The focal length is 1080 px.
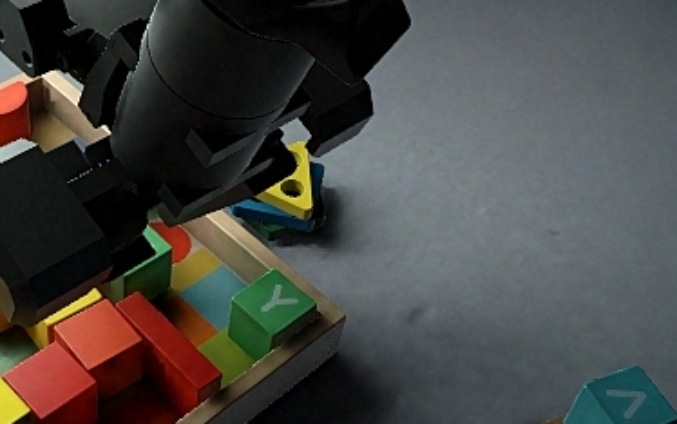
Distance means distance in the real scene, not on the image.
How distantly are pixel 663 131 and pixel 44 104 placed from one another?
1.240 feet

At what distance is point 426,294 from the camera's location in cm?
56.2

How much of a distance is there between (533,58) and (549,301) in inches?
8.17

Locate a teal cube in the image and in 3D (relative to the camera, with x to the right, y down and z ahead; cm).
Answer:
[634, 417], at (11.7, 8.1, 43.6)

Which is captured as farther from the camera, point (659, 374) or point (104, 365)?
point (659, 374)

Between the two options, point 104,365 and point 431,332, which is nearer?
point 104,365

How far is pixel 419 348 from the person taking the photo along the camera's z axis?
0.54m

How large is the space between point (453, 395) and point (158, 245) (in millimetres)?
158

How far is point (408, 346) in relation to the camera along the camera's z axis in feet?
1.76

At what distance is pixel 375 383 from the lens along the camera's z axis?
51.9 cm

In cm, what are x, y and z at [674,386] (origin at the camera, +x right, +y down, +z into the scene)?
(16.6, 8.6, 54.5)

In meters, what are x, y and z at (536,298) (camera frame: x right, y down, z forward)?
(0.104, 0.045, 0.572)

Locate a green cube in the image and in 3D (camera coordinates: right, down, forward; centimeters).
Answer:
(274, 307), at (-3.0, 4.4, 49.5)

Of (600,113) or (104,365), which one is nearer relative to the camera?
(104,365)

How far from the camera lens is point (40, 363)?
455 mm

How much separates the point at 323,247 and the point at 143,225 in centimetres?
17.5

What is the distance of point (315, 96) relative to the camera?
0.46 meters

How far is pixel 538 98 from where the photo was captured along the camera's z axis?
0.69 m

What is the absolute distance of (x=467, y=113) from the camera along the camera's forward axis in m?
0.67
